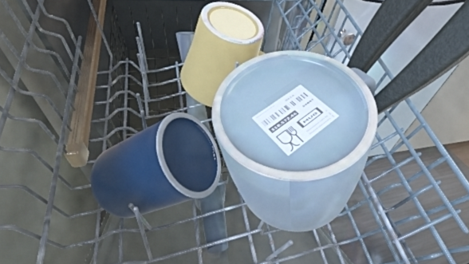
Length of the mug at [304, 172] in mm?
~99 mm.
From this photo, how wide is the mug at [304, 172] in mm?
~70 mm.
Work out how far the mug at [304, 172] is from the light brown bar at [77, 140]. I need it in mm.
~302 mm.
